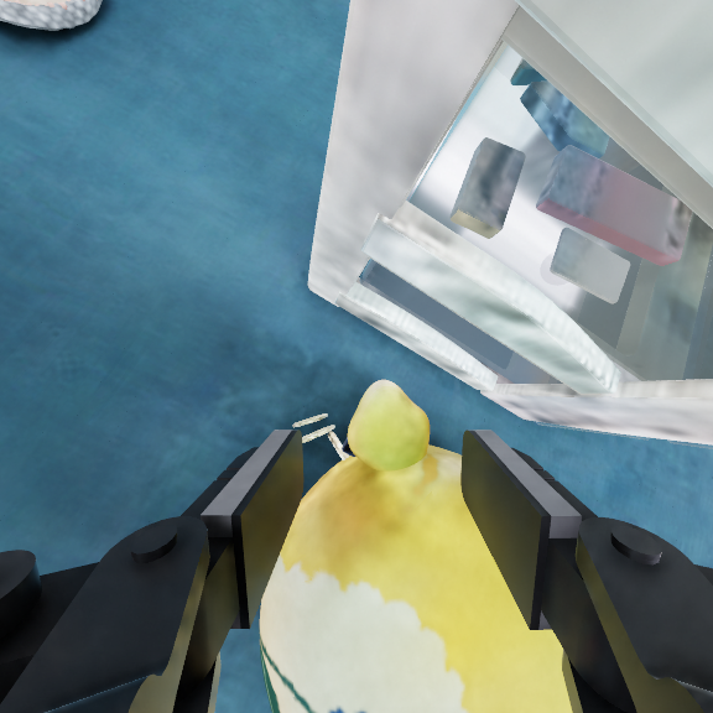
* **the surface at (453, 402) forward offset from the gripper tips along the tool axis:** 0.081 m.
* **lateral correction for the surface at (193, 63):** Left.
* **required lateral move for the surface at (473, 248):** Right.
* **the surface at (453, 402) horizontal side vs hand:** Right.
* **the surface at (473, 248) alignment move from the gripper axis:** Right: 0.025 m; up: 0.061 m.
